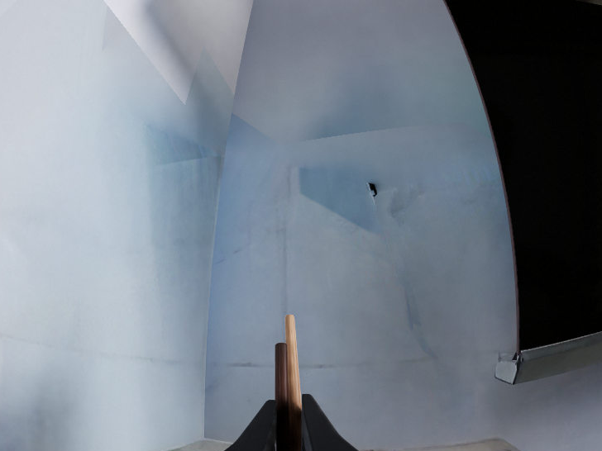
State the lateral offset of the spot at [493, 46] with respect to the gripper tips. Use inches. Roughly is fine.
Something like 6 inches right.
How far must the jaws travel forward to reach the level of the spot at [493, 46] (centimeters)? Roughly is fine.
Approx. 14 centimeters.
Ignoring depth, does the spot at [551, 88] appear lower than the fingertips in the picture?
No.
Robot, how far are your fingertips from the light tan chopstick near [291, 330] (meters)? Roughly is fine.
Roughly 0.03 meters.
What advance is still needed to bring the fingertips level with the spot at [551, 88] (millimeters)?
Approximately 120 millimeters.
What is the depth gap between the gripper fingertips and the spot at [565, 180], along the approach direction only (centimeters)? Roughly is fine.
Something like 10 centimeters.
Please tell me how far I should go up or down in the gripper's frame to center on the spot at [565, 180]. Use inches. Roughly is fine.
Go 3 inches up.
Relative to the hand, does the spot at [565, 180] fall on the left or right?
I'd say right.
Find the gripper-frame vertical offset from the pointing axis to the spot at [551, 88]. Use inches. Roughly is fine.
You'd move 6 inches up.
